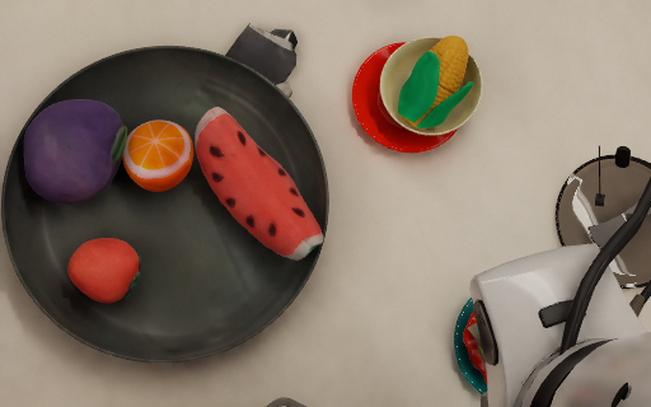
> camera to the yellow corn at (x=448, y=68) distance pls
Its depth is about 78.9 centimeters.
> Compute the depth of the red strawberry at (x=103, y=263) in camera coordinates.
Approximately 73.8 centimeters.
> What is the true 3D distance from the red strawberry at (x=103, y=263) to the yellow corn at (x=448, y=68)?
Somewhere around 30.4 centimeters.
> How far from the camera would you say the watermelon slice at (x=233, y=171) is?
Close to 76.1 centimeters.
